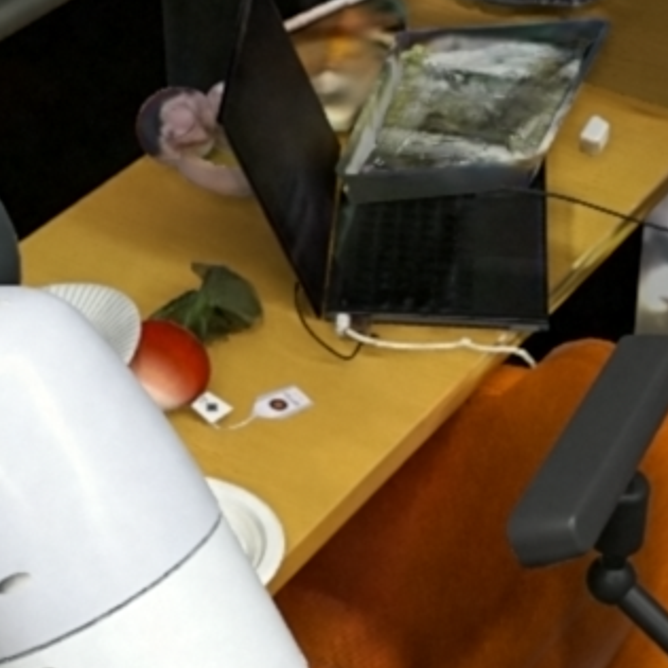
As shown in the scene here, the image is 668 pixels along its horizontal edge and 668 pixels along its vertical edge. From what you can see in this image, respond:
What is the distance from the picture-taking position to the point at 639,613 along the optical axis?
103.8cm

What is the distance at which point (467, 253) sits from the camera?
1919mm

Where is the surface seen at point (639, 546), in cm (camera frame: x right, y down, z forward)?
(15.3, 10.7, 102.2)

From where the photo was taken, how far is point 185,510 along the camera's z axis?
71.3cm

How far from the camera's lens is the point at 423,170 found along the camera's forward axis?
1.956 meters

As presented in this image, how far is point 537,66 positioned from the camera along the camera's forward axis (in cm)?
217.4

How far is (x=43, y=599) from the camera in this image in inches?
27.08

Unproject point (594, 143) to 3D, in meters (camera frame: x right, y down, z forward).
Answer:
(0.264, -0.194, 2.079)

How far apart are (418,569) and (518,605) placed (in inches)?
5.36

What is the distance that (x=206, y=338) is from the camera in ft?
6.019

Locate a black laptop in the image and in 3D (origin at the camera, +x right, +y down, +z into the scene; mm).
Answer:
(450,247), at (109, -81, 1928)

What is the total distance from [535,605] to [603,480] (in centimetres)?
79.3

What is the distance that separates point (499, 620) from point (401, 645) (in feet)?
0.441

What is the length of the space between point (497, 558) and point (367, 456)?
0.175 meters

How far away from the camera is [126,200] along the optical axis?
6.634ft
